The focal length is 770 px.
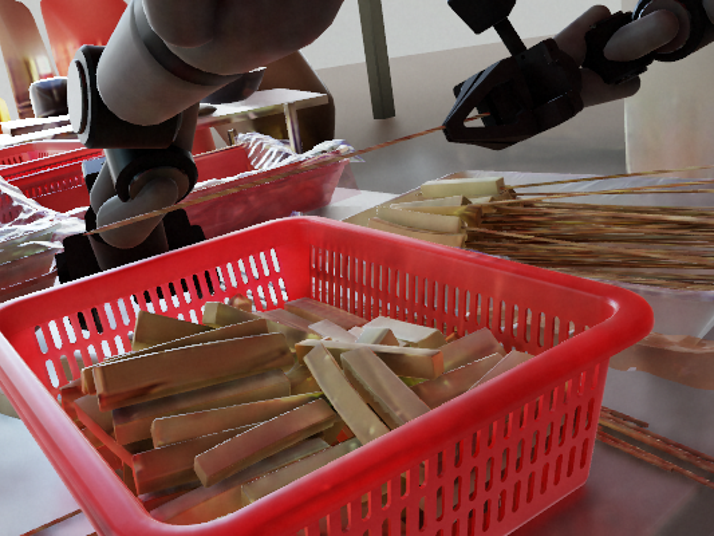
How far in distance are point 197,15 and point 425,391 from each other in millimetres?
209

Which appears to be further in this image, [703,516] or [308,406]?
[703,516]

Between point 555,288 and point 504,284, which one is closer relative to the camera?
point 555,288

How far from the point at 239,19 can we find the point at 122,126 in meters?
0.212

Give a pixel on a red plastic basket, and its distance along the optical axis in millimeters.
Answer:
(603, 316), 391 millimeters

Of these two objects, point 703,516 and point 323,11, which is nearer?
point 323,11

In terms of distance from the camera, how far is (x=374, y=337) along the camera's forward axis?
0.445m

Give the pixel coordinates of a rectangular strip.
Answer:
(137,386)

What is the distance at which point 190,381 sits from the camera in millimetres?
383

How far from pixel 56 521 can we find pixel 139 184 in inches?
8.66

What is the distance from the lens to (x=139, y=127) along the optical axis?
1.562 feet

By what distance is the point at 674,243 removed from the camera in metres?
0.637

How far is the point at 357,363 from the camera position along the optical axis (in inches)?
15.14

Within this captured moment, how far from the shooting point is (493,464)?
0.349 m

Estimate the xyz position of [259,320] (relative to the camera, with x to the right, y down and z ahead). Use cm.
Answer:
(-5.3, 2.9, 41.9)

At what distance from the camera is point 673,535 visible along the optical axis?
0.389 m

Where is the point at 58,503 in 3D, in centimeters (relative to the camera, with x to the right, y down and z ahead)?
(-18.4, 14.5, 46.9)

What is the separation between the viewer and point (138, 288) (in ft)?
1.849

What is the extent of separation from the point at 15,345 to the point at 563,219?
0.427m
